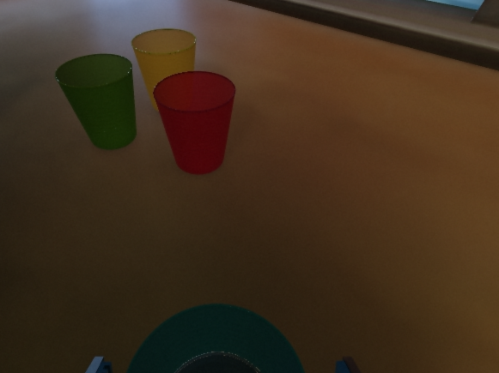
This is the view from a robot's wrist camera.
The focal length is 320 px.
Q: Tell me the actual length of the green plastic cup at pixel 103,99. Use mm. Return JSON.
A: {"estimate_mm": 100}
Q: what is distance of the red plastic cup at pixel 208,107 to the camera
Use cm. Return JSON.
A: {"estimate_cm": 34.2}
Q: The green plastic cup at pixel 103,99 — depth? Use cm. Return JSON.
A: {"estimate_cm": 31.2}
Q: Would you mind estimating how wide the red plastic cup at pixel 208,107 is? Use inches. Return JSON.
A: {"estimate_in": 2.5}
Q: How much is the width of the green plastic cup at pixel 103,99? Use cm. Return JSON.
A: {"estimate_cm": 6.3}
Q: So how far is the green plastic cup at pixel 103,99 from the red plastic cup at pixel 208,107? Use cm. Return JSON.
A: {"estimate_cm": 10.4}
